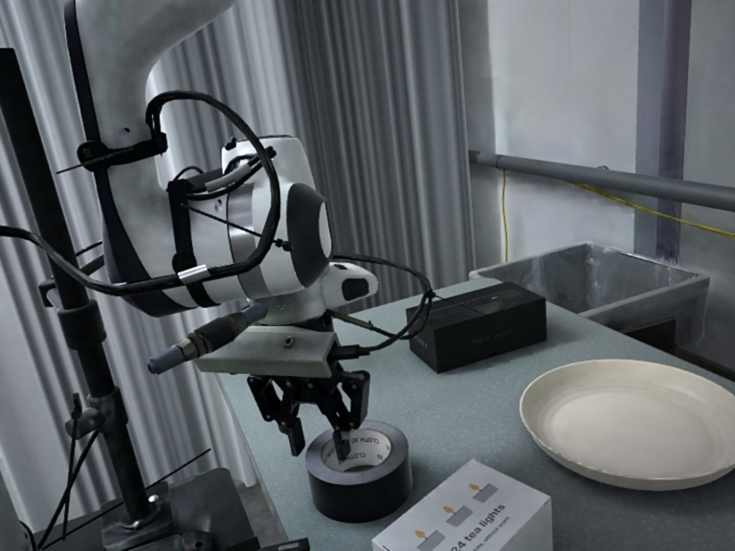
Looking at this photo, is the surface at (612,287) farther from the camera than the beige plate at (670,436)? Answer: Yes
The surface at (373,388) vs the surface at (300,157), which is nearer the lens? Answer: It's the surface at (300,157).
Depth of the surface at (370,517) from the viewer? Answer: The camera is 24.2 inches from the surface at (370,517).
Depth check: is the surface at (129,142) in front of the surface at (362,404) from the camera's point of view? Answer: Yes
Estimate the real-world distance between the surface at (370,517) and the surface at (233,121). Answer: I get 17.1 inches.
